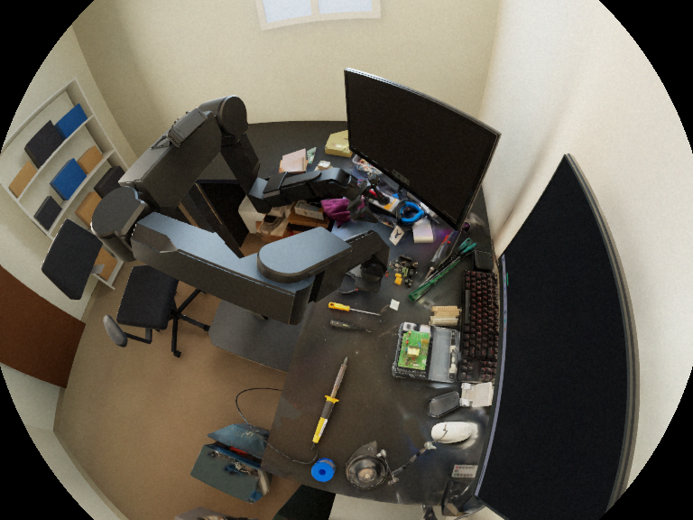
sensor-to-green circuit board at 412,346 distance:
60.2 cm
the grey rectangular case at 442,357 camera distance:
63.2 cm
closest to lens, the office chair at 146,286 or the surface at 480,94:
the surface at 480,94
the round metal stand at 363,476/the surface at 381,10 closer to camera:
the round metal stand at 363,476
